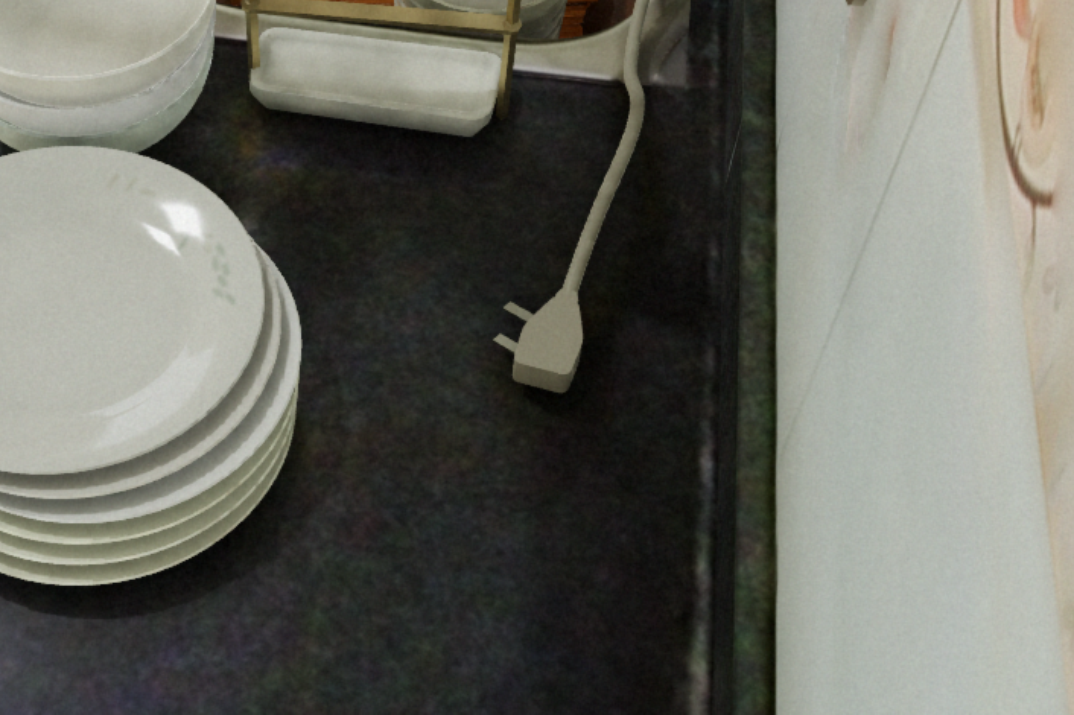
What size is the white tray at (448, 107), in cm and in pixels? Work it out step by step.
Actual size ≈ 14.0 cm
Edges: (257, 67), (497, 97)
Size in the image = sqrt((497 - 257)^2 + (97 - 67)^2) = 242 px
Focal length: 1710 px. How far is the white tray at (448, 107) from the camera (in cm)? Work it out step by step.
Depth = focal length * actual size / size in the image = 1710 * 14.0 / 242 = 98.9 cm
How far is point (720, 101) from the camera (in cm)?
100.1
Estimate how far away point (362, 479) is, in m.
0.842
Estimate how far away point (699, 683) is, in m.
0.774
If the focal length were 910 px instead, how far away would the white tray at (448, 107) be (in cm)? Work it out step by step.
Depth = focal length * actual size / size in the image = 910 * 14.0 / 242 = 52.6 cm
